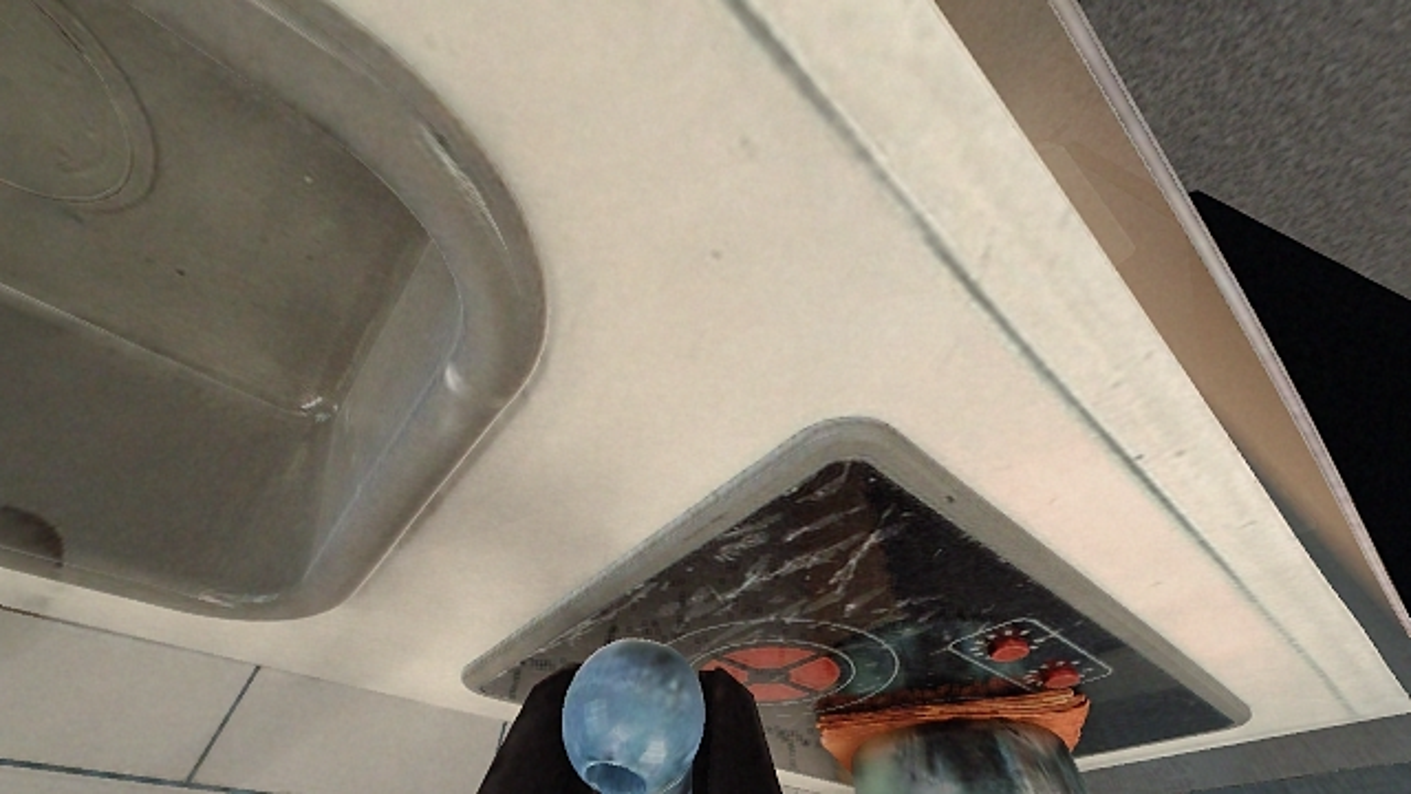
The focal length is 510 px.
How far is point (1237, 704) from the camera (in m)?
0.21
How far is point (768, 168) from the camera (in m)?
0.07
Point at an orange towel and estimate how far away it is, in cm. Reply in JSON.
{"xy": [1068, 709], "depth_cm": 19.0}
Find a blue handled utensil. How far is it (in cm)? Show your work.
Position in the image: (644, 717)
Opposite edges: (562, 716), (704, 716)
Size in pixels = 704 − 562 = 142 px
True size ≈ 2.2 cm
Distance = focal length × true size ÷ size in pixels = 510 × 2.2 ÷ 142 = 7.9 cm
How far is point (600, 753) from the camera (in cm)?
7.4
